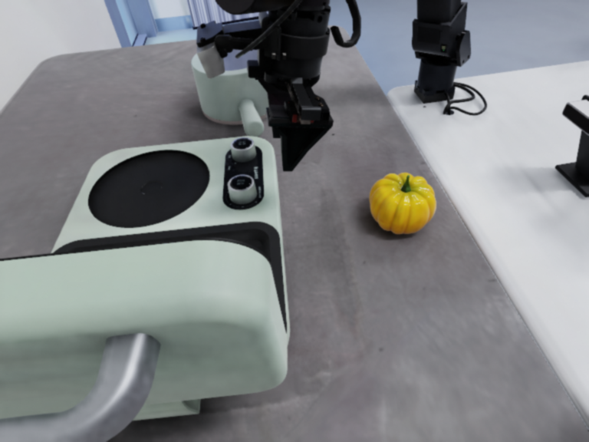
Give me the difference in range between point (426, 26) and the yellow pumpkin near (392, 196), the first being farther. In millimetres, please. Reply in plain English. Approximately 139 millimetres.
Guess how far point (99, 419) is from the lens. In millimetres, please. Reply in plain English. Somewhere near 138 millimetres.
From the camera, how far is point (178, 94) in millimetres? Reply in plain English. The camera is 802 millimetres from point (178, 94).
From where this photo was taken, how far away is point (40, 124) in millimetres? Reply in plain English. Roughly 747 millimetres.
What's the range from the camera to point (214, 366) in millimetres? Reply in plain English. 206 millimetres from the camera.
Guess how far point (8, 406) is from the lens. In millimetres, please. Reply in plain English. 236 millimetres.
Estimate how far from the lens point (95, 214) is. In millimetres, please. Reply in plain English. Maybe 477 millimetres.
